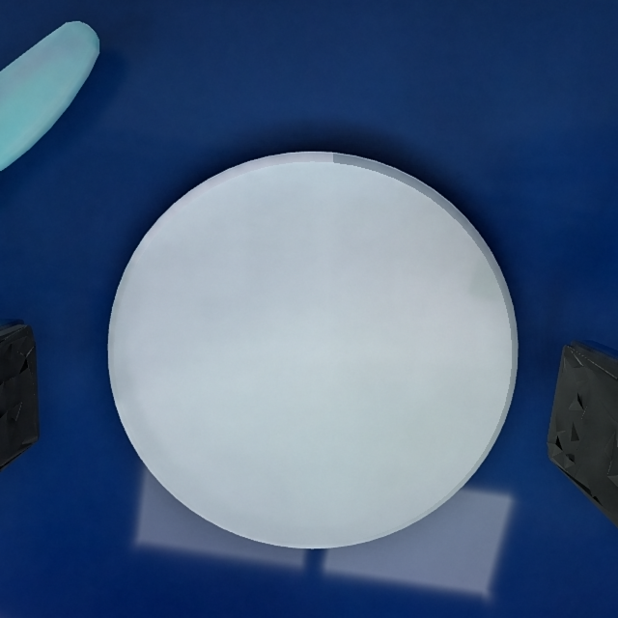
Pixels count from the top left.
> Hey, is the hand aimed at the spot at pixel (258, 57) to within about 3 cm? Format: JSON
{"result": false}
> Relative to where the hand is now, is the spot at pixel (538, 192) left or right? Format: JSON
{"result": "right"}
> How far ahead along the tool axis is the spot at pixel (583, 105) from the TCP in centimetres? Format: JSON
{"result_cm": 2}
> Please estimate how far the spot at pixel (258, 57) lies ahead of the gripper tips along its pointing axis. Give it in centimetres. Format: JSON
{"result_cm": 2}
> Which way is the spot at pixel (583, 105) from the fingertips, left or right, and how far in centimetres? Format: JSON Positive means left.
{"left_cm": -6}
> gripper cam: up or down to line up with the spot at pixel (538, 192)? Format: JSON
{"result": "up"}
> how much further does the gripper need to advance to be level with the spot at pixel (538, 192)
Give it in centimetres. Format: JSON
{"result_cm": 2}
